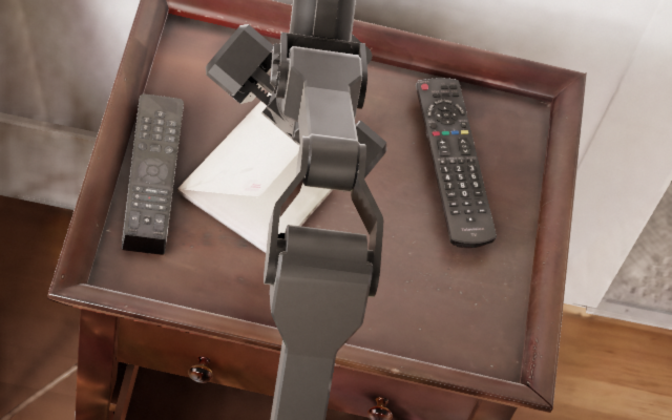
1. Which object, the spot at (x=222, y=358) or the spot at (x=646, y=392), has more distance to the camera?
the spot at (x=646, y=392)
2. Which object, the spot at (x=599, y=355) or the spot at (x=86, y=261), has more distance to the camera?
the spot at (x=599, y=355)
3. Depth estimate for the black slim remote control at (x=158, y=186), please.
1.66 meters
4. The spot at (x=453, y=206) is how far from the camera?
1.70 meters
